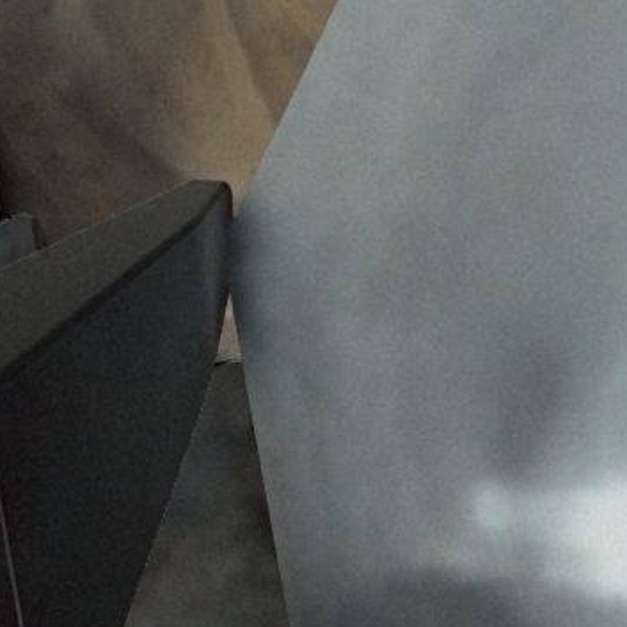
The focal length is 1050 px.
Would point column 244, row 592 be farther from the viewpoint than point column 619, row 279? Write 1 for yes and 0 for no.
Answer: 1
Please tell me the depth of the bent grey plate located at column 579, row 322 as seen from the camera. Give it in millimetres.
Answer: 103 millimetres
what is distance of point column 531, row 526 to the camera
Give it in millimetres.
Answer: 104 millimetres
